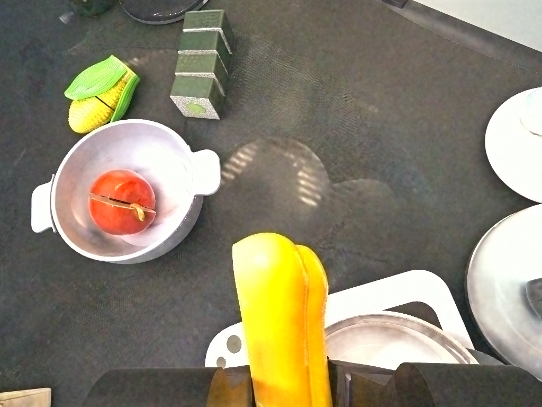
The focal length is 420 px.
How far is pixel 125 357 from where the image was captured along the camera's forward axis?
0.34 metres

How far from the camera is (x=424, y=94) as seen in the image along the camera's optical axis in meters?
0.37

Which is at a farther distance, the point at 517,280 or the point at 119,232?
the point at 119,232

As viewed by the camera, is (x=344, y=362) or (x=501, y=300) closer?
(x=344, y=362)

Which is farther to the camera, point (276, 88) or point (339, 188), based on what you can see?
point (276, 88)

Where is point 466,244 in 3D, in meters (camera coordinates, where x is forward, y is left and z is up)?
(0.322, -0.149, -0.031)

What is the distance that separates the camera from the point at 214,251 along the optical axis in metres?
0.35

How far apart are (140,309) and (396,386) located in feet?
1.00

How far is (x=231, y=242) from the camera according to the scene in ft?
1.16

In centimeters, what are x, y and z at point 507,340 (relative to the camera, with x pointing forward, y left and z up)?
(26.7, -15.0, -8.7)

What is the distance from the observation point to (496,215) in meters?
0.33

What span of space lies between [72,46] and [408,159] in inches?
14.44

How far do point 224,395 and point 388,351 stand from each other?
22.2 cm

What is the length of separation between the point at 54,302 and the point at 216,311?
0.15 meters

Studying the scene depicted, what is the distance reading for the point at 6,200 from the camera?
405mm

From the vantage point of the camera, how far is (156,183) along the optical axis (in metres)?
0.38

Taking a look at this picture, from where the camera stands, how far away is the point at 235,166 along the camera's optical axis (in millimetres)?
376
